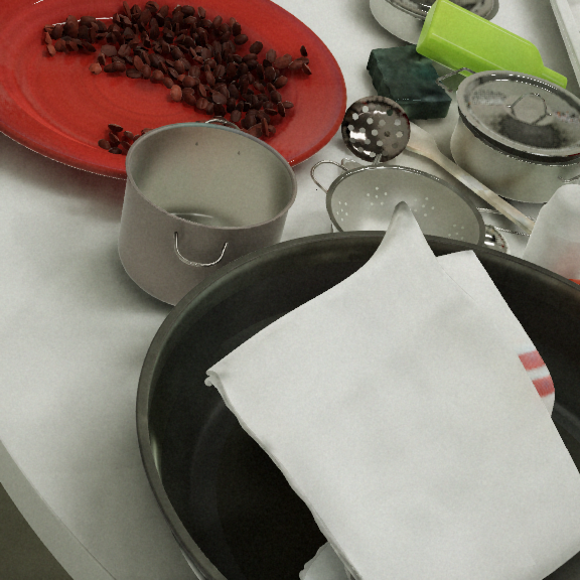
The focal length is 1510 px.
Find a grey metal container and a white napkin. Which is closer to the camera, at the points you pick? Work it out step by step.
Grey metal container: at (208, 194), depth ≈ 89.3 cm
White napkin: at (409, 398), depth ≈ 70.2 cm
Comparison: 70.2 < 89.3
Closer to the camera: white napkin
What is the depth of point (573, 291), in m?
0.84
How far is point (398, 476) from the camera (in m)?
0.68
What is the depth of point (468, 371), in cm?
72.3
